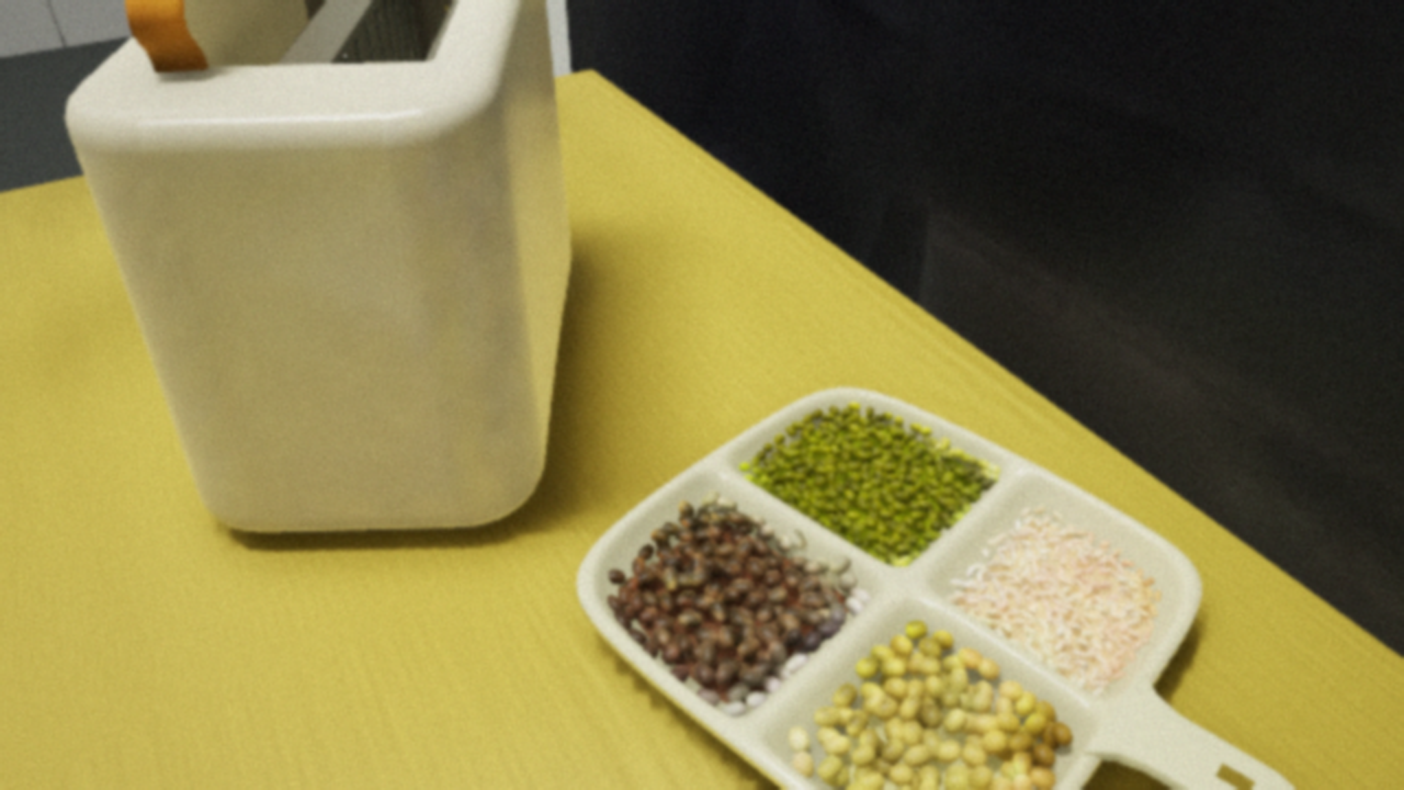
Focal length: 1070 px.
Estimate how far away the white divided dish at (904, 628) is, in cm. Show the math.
Actual span ≈ 20.1 cm
Edges: (577, 589), (1201, 589)
Span in pixels = 1201 - 577 = 624 px
Distance from the camera = focal length * actual span / span in pixels = 1070 * 20.1 / 624 = 34.5 cm
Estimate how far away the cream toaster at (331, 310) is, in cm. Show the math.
Actual span ≈ 16.9 cm
Edges: (303, 28), (353, 530)
Span in pixels = sqrt((353 - 303)^2 + (530 - 28)^2) = 504 px
Distance from the camera = focal length * actual span / span in pixels = 1070 * 16.9 / 504 = 35.9 cm
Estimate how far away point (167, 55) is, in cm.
31.2
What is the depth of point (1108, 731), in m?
0.30
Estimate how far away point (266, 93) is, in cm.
30.2
